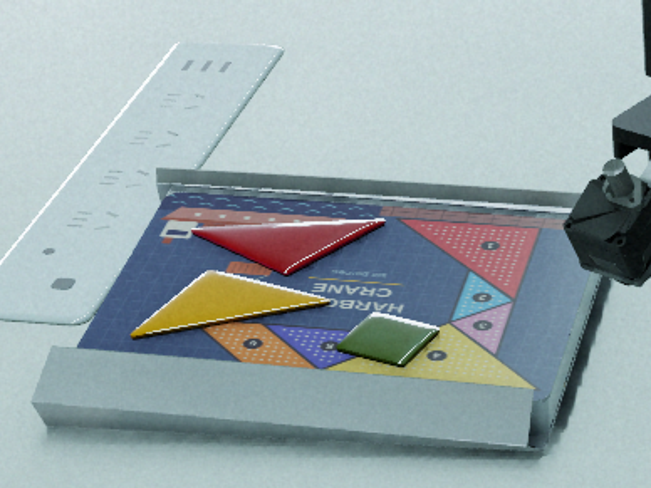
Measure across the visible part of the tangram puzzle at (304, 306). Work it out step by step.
True size ≈ 20.0 cm
Edge pixels: (105, 296), (587, 321)
Size in pixels = √((587 − 105)² + (321 − 296)²) = 483 px
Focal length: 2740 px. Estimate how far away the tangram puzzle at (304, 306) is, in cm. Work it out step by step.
Distance from the camera = focal length × true size ÷ size in pixels = 2740 × 20.0 ÷ 483 = 113.5 cm
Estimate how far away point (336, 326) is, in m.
1.107
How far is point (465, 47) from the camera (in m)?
1.383
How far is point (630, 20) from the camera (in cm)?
139.7
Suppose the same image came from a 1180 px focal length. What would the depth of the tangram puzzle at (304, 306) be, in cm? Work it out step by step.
Distance from the camera = focal length × true size ÷ size in pixels = 1180 × 20.0 ÷ 483 = 48.9 cm
